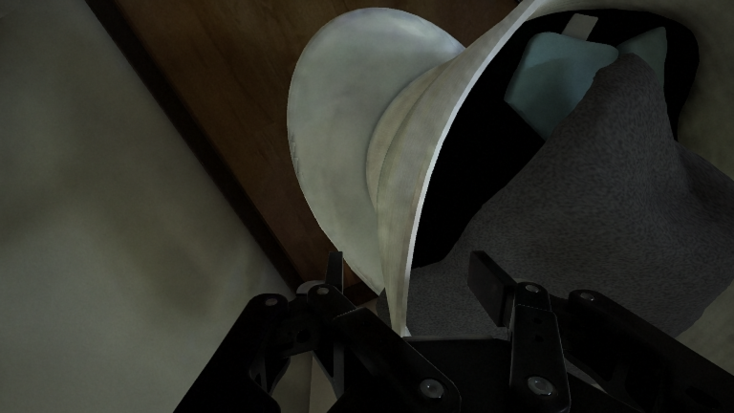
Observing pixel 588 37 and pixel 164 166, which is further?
pixel 164 166

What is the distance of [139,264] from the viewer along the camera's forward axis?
1.555 feet

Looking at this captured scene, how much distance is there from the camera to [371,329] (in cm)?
8.6

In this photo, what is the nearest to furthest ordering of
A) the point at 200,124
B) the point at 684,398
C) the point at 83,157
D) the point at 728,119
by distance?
the point at 684,398 → the point at 728,119 → the point at 83,157 → the point at 200,124

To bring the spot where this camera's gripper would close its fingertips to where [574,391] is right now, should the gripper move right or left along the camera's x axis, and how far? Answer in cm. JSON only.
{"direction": "right", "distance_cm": 3.1}

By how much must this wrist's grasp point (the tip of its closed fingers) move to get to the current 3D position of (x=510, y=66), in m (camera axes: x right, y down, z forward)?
(0.099, -0.148, 0.079)

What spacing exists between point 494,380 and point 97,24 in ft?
2.999

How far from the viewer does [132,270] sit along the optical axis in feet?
1.505

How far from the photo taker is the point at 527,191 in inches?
7.86

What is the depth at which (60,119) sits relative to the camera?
1.484 feet

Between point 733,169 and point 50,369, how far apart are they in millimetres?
730

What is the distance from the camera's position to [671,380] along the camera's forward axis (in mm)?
76

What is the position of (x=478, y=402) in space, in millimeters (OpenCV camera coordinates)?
(27, 47, 72)

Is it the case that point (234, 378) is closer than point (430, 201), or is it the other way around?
point (234, 378)

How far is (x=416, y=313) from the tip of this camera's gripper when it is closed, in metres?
0.111

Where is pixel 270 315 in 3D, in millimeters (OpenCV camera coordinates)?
(-32, 36, 98)

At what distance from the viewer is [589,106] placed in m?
0.186

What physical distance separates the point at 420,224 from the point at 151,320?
1.437 feet

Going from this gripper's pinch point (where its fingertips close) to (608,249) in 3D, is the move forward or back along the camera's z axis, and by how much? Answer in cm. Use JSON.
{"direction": "forward", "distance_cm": 2.1}

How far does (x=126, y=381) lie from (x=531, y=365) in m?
0.503

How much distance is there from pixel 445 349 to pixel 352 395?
0.031 metres

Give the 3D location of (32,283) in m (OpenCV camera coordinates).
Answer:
(-0.375, 0.086, 0.335)

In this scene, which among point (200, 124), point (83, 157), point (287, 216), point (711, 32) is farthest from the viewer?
point (287, 216)

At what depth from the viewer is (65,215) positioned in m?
0.399

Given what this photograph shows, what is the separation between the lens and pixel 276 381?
10.3 cm

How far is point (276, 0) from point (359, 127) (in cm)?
52.1

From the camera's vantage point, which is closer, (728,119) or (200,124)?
(728,119)
